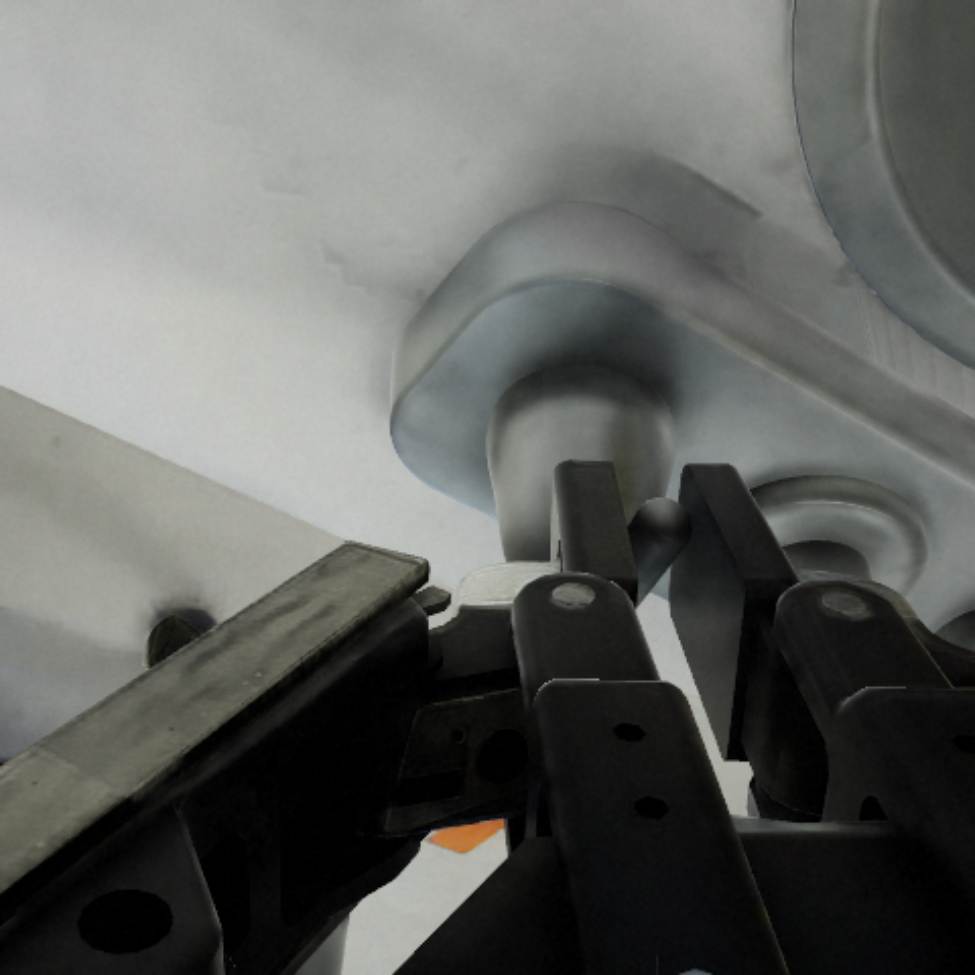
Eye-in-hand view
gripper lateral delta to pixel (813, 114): 0.026 m to the right.
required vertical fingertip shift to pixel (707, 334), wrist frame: 0.017 m up.
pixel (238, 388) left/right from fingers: 0.064 m to the left.
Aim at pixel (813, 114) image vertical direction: Up.
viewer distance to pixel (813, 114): 0.183 m.
